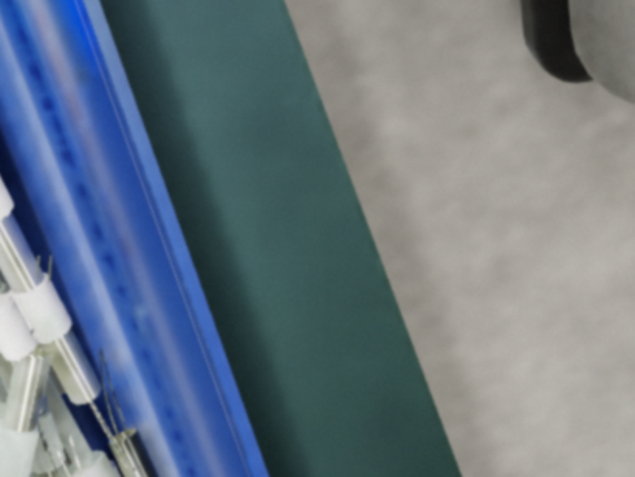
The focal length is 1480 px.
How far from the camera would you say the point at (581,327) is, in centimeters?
99.4 cm

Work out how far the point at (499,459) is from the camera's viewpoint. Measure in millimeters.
1029 mm

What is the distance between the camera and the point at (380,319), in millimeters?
175 mm

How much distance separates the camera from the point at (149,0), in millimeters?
156 mm

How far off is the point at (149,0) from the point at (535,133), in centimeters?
79.2 cm

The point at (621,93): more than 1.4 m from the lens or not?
no

